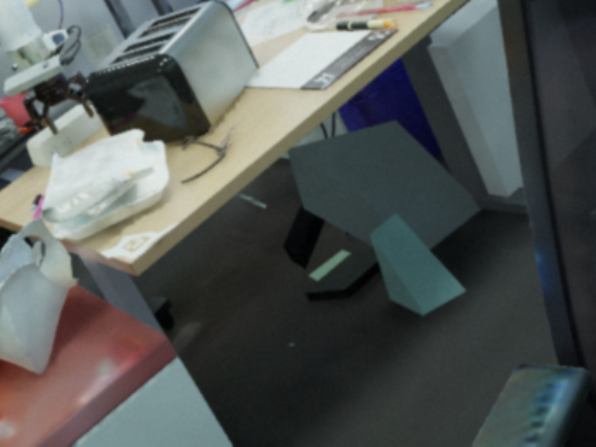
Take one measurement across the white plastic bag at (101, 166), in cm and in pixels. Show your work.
Actual size ≈ 20.7 cm
Endpoints: (44, 196), (143, 146)
Size in pixels = √((143 - 44)² + (196 - 146)²) = 111 px
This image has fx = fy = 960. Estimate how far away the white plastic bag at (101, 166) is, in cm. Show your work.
Distance = focal length · actual size / size in pixels = 960 · 20.7 / 111 = 179.0 cm
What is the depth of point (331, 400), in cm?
220.7
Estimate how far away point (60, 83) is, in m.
2.065
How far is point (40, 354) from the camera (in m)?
1.739
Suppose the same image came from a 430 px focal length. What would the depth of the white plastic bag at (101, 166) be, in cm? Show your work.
Distance = focal length · actual size / size in pixels = 430 · 20.7 / 111 = 80.2 cm
